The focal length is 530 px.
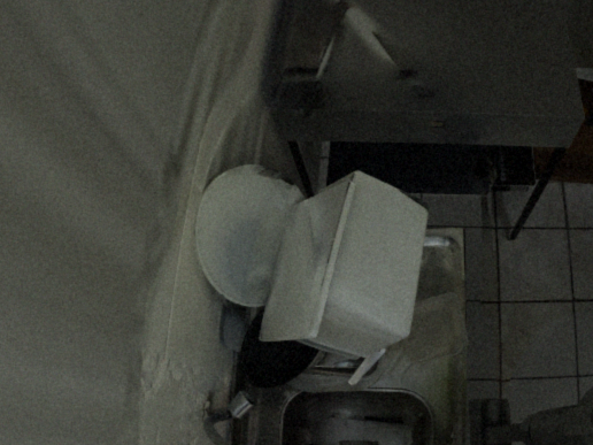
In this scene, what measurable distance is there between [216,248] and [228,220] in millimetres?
61

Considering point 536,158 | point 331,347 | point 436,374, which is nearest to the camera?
point 331,347

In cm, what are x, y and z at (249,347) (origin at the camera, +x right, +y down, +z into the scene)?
(-10.0, 25.7, 107.6)

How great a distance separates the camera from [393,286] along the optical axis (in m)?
0.939

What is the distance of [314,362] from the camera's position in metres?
1.084

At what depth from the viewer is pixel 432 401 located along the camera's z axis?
1120 millimetres

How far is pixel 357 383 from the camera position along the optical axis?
1067mm

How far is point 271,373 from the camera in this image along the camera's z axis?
3.453ft

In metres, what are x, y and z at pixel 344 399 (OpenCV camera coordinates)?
(0.107, 0.437, 1.259)

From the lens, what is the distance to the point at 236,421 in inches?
45.23

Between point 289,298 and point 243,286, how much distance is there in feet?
0.333

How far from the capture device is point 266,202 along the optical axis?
3.521 ft

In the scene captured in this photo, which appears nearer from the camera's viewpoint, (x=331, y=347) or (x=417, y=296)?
(x=331, y=347)

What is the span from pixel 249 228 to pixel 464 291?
0.520 meters

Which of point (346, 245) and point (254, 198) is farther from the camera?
point (254, 198)

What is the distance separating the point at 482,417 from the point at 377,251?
1.258 ft

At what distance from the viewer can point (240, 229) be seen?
1.024 meters
